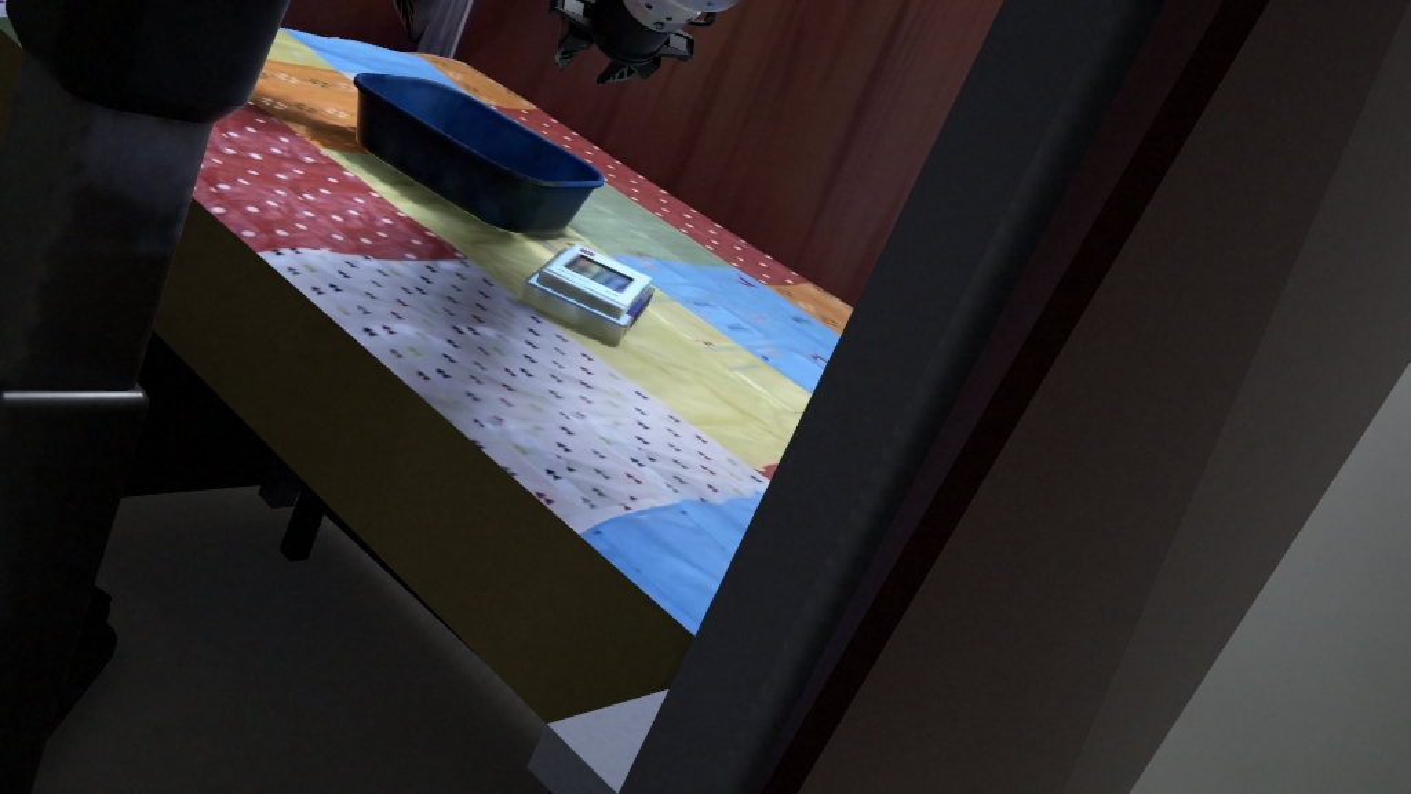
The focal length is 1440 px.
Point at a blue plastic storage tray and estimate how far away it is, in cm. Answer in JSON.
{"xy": [434, 149], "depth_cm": 134.5}
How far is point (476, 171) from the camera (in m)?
1.33
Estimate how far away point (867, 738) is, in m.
0.68
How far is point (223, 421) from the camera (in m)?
2.12
